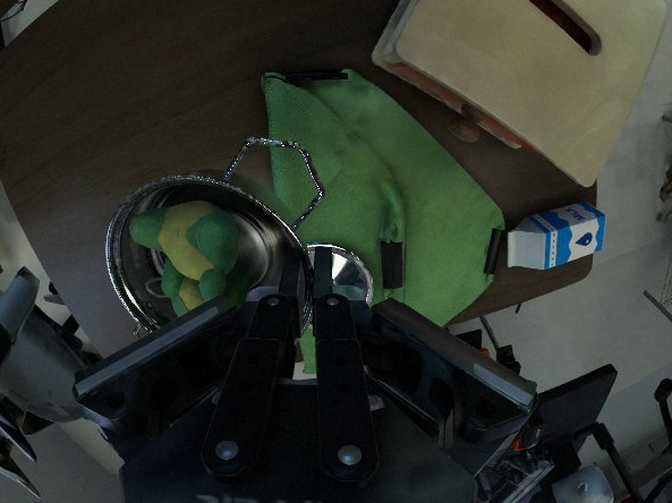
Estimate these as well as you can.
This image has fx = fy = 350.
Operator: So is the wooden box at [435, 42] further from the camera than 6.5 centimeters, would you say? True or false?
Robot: true
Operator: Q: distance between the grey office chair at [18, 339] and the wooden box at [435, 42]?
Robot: ~104.8 centimeters
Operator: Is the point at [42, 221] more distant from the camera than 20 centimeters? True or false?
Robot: true
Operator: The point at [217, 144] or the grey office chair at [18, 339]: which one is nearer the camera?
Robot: the point at [217, 144]
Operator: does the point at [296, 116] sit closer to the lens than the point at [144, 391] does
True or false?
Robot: false
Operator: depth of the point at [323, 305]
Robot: ~11.2 centimeters
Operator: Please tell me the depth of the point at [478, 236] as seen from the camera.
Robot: ~31.1 centimeters
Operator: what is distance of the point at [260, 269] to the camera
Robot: ~17.3 centimeters
